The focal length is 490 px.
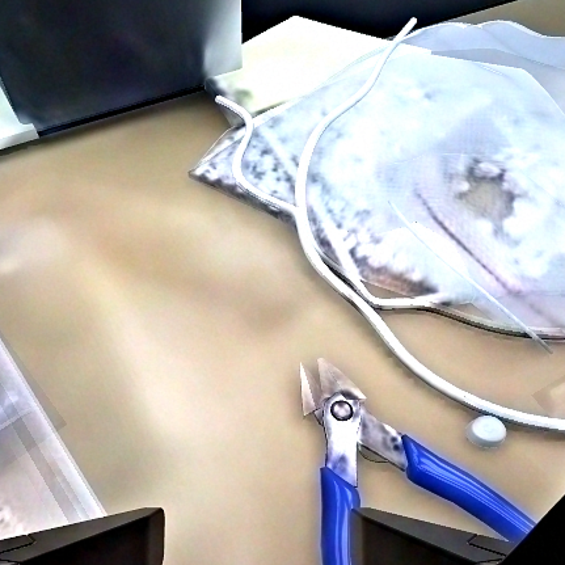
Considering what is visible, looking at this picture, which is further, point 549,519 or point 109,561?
point 109,561

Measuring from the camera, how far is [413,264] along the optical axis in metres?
0.261

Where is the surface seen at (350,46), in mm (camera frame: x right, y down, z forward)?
(56, -192, 423)

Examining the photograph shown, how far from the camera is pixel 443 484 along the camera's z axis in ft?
0.619

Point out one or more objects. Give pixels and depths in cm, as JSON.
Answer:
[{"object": "blue handled pliers", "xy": [481, 502], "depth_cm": 18.4}, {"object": "white cord", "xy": [366, 306], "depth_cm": 24.6}, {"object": "small white cap", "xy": [485, 434], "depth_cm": 20.8}]

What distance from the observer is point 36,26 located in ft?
0.973

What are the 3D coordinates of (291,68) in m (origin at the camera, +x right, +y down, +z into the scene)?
(0.007, -0.164, 0.395)

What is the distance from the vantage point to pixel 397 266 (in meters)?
0.263

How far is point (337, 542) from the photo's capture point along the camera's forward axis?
0.171 metres

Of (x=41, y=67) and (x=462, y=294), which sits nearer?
(x=462, y=294)

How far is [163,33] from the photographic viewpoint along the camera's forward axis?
341mm

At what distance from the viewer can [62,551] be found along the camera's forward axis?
0.056 m

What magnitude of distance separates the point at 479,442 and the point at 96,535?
7.27 inches

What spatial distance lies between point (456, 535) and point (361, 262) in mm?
208

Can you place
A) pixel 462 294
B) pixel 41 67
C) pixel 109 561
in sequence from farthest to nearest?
pixel 41 67, pixel 462 294, pixel 109 561

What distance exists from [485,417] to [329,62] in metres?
0.305

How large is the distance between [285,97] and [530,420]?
10.62 inches

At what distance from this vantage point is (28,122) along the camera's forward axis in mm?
328
